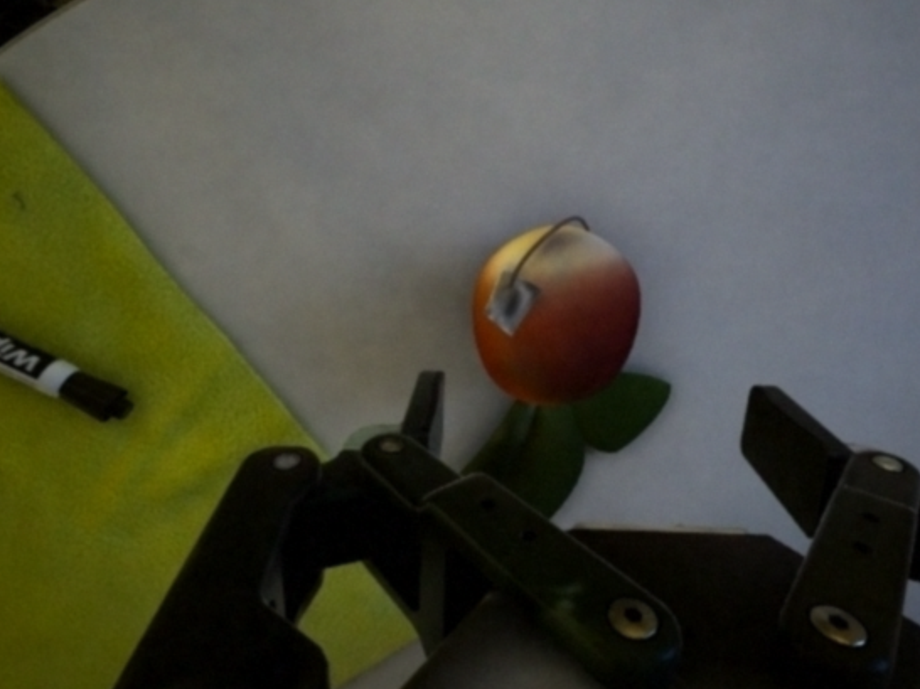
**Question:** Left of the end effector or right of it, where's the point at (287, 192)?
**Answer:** Left for the point at (287, 192).

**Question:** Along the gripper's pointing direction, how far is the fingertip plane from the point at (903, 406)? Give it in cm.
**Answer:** Roughly 12.1 centimeters ahead of the tips.

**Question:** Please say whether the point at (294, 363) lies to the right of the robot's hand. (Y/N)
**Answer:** N

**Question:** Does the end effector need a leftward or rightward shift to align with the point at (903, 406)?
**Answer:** I'm going with right.

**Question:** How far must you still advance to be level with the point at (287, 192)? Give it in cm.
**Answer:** 12.2 centimeters from the fingertips.

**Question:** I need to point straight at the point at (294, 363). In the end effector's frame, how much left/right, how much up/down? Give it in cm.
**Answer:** It's 13.3 centimeters left and 4.2 centimeters down in the gripper's frame.

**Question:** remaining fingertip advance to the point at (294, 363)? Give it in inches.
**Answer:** 4.8 inches ahead.

